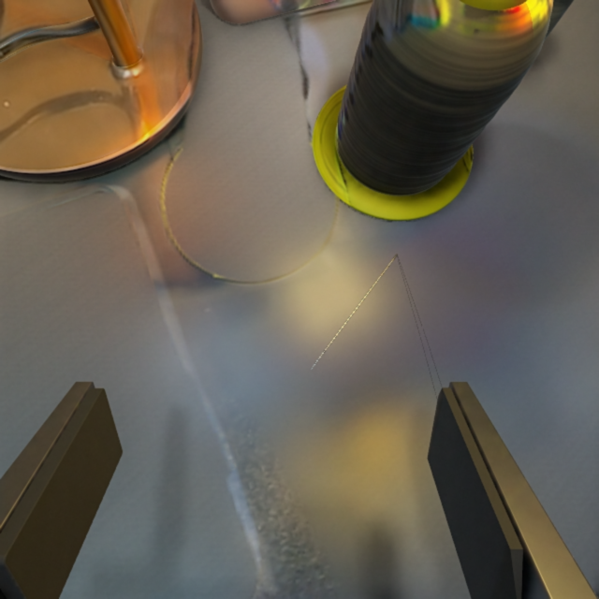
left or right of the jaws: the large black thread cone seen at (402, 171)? Right
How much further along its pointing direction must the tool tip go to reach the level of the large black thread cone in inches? About 3.6 in
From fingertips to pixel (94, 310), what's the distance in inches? About 4.1 in
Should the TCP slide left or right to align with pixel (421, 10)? Right
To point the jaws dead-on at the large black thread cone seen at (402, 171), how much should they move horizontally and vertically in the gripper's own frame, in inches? Right: 1.8 in, up: 1.6 in
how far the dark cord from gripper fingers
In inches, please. About 7.1 in
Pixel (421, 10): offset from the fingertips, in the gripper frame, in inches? Right: 1.5 in, up: 3.5 in, forward: 2.3 in
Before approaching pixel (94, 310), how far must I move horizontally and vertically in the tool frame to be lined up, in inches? Left: 3.0 in, down: 0.4 in
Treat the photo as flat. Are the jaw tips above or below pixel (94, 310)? Below
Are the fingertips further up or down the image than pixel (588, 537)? Up
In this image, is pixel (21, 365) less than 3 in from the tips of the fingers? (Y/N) N
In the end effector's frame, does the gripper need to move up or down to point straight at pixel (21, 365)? Down
